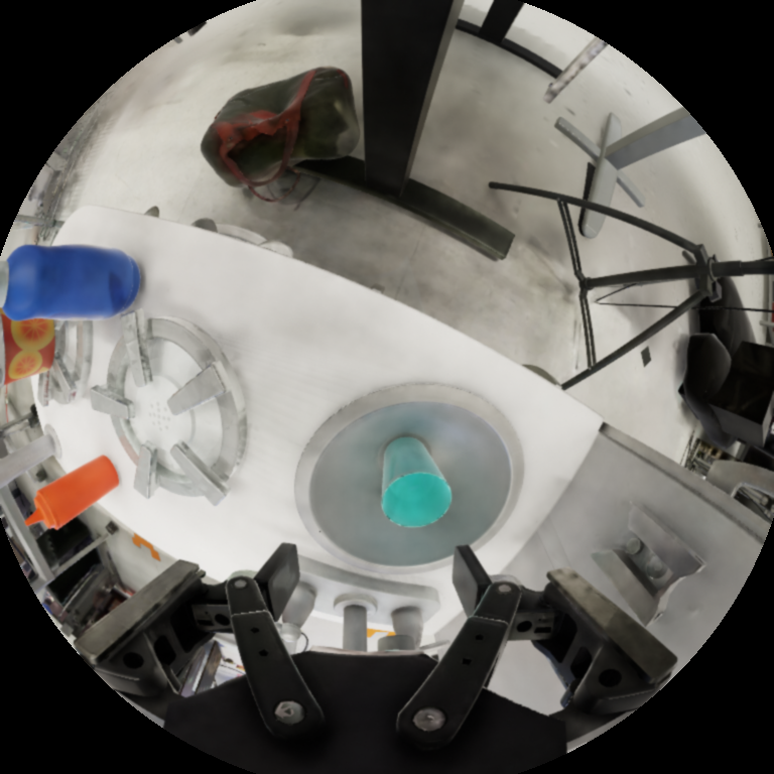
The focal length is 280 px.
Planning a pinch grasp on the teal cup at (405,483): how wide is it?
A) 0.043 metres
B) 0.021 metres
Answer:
A
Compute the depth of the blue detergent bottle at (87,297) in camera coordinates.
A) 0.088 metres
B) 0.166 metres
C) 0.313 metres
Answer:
A
